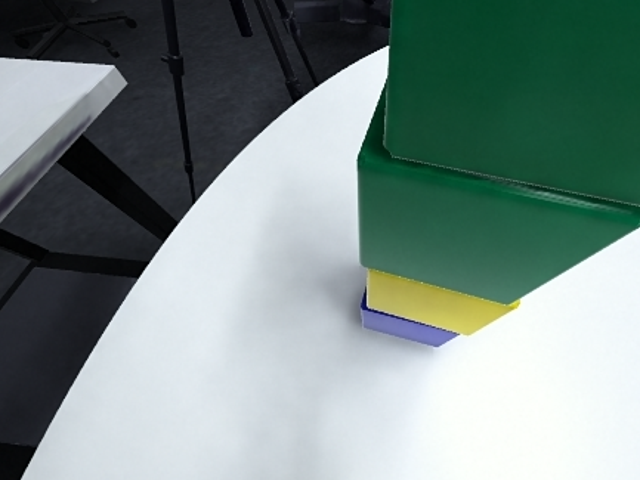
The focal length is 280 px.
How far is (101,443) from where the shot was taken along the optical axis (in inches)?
7.05

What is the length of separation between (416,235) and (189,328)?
0.179m

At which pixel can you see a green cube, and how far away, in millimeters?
(457, 247), 59 millimeters

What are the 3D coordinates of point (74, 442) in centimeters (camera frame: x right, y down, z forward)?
(-12.1, 10.4, 18.2)

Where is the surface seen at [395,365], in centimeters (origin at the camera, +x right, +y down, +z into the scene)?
(5.0, 7.4, 16.5)

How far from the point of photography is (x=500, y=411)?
0.472 ft

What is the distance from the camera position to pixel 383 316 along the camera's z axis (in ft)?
0.444

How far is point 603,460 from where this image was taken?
0.409 feet

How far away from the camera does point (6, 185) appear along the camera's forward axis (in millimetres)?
318

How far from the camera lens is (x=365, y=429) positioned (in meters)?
0.155

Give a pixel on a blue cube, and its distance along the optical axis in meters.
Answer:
(419, 328), 0.135 meters

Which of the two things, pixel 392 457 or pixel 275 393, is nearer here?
pixel 392 457

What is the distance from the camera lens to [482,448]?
139 mm

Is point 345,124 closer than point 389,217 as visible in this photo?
No

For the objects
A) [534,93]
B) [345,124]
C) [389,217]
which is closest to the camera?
[534,93]

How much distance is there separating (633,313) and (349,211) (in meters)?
0.208

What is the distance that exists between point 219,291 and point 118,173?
43.7cm

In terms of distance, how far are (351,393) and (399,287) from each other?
0.099 meters

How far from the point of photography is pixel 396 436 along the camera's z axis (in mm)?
150
